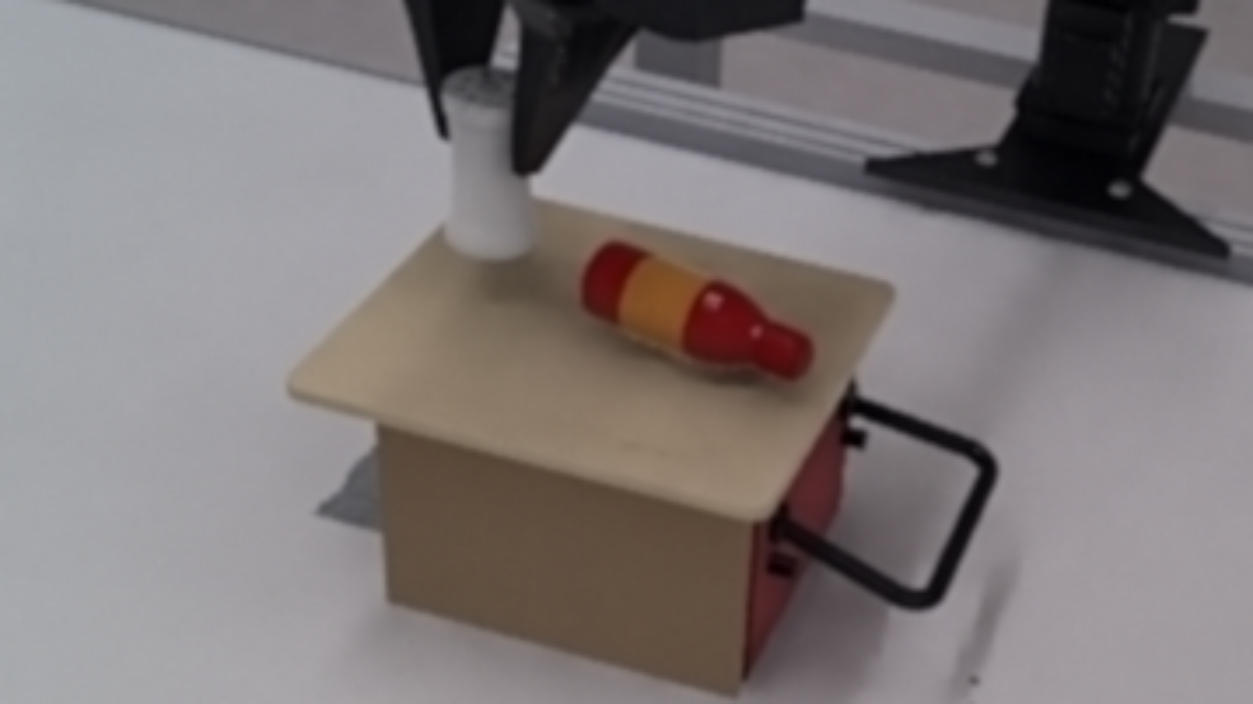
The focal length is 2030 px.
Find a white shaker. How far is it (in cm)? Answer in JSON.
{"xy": [470, 96], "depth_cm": 64.2}
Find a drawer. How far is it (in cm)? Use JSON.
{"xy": [817, 481], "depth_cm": 72.6}
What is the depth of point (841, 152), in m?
0.996
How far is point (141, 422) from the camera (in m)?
0.784
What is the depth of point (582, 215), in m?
0.740
